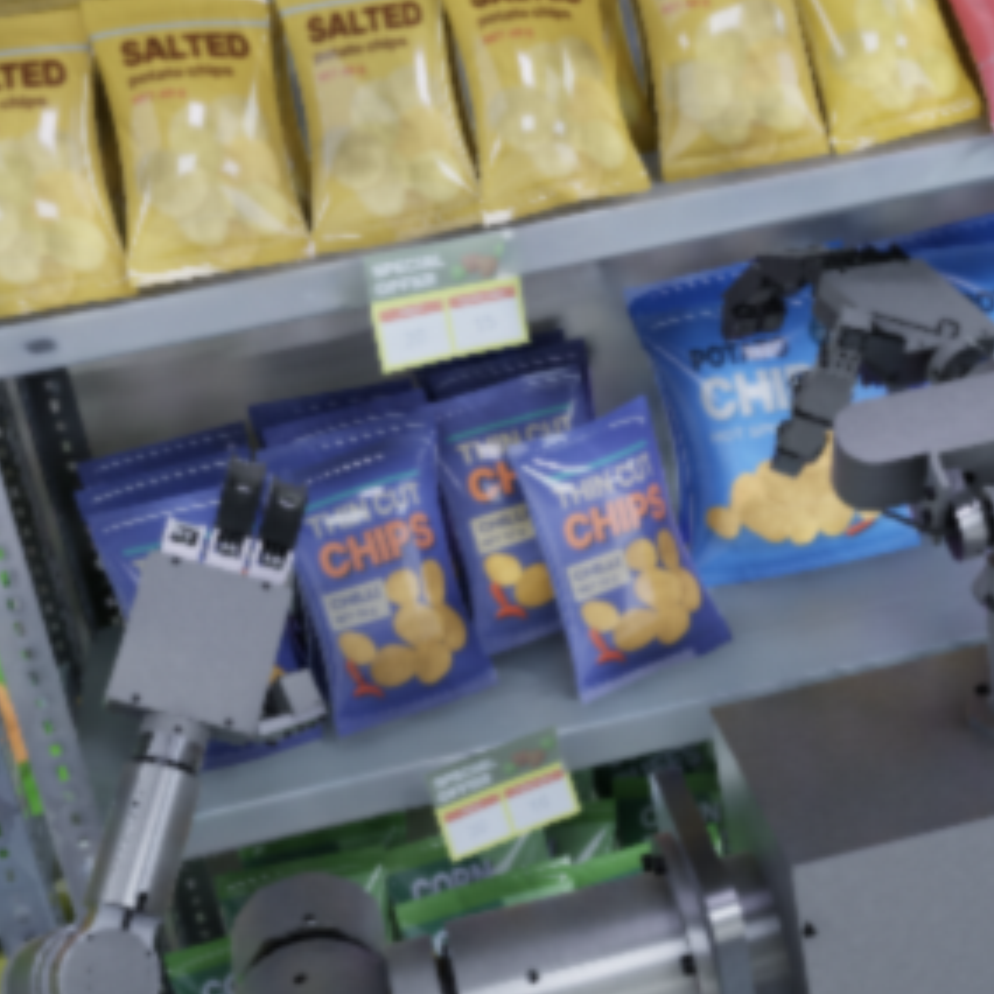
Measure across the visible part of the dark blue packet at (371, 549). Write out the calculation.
Actual size ≈ 20.6 cm
Edges: (343, 451), (419, 712)
Size in the image = sqrt((419 - 343)^2 + (712 - 451)^2) = 272 px
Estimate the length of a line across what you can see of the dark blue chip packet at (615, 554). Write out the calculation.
Actual size ≈ 19.7 cm
Edges: (570, 430), (657, 671)
Size in the image = sqrt((657 - 570)^2 + (671 - 430)^2) = 256 px
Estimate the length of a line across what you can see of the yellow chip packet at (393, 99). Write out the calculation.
Actual size ≈ 9.8 cm
Edges: (304, 114), (450, 90)
Size in the image = sqrt((450 - 304)^2 + (114 - 90)^2) = 148 px
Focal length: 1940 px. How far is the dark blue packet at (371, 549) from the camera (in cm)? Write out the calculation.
Distance from the camera = focal length * actual size / size in the image = 1940 * 20.6 / 272 = 146.9 cm
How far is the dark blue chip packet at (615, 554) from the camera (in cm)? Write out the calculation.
Distance from the camera = focal length * actual size / size in the image = 1940 * 19.7 / 256 = 149.3 cm
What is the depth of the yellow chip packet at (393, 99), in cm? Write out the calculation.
Distance from the camera = focal length * actual size / size in the image = 1940 * 9.8 / 148 = 128.5 cm
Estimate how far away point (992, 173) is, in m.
1.339
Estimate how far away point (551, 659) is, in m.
1.535
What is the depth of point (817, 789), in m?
0.980
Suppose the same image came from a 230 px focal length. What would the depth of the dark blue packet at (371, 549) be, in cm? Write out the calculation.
Distance from the camera = focal length * actual size / size in the image = 230 * 20.6 / 272 = 17.4 cm
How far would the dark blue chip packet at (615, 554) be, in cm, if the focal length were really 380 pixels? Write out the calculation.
Distance from the camera = focal length * actual size / size in the image = 380 * 19.7 / 256 = 29.2 cm
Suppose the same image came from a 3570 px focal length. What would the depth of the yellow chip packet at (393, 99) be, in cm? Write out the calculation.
Distance from the camera = focal length * actual size / size in the image = 3570 * 9.8 / 148 = 236.4 cm
